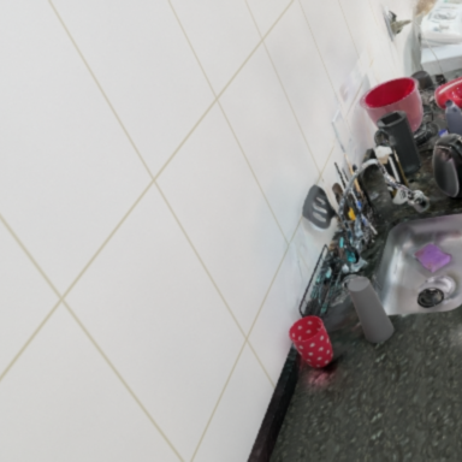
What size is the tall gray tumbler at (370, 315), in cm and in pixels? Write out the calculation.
Real size ~ 18.0 cm
Opposite edges: (353, 279), (383, 340)
Size in the image = sqrt((383 - 353)**2 + (340 - 279)**2) = 68 px
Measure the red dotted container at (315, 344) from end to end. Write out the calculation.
Real size ~ 13.2 cm
Opposite edges: (300, 318), (323, 365)
Size in the image = sqrt((323 - 300)**2 + (365 - 318)**2) = 52 px
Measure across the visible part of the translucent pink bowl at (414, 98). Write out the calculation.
Real size ~ 22.0 cm
Opposite edges: (359, 104), (421, 104)
Size in the image = 421 - 359 = 62 px
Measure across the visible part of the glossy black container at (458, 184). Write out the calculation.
Real size ~ 20.2 cm
Opposite edges: (457, 134), (457, 199)
Size in the image = 199 - 134 = 65 px
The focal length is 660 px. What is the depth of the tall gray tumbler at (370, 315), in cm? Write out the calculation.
Depth = focal length * real size / size in the image = 660 * 18.0 / 68 = 174.7 cm
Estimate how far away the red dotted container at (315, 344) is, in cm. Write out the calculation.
Depth = focal length * real size / size in the image = 660 * 13.2 / 52 = 167.5 cm
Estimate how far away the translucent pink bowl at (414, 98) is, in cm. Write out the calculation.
Depth = focal length * real size / size in the image = 660 * 22.0 / 62 = 234.2 cm
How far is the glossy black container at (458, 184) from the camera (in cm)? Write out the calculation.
Depth = focal length * real size / size in the image = 660 * 20.2 / 65 = 205.1 cm
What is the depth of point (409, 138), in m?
2.232
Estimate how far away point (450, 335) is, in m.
1.617
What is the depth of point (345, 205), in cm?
201.0
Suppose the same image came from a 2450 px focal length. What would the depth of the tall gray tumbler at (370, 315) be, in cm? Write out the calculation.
Depth = focal length * real size / size in the image = 2450 * 18.0 / 68 = 648.5 cm
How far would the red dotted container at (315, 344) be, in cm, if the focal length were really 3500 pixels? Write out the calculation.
Depth = focal length * real size / size in the image = 3500 * 13.2 / 52 = 888.5 cm
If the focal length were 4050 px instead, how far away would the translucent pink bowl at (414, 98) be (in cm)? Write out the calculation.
Depth = focal length * real size / size in the image = 4050 * 22.0 / 62 = 1437.1 cm
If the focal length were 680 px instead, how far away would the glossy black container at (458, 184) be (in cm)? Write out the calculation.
Depth = focal length * real size / size in the image = 680 * 20.2 / 65 = 211.3 cm
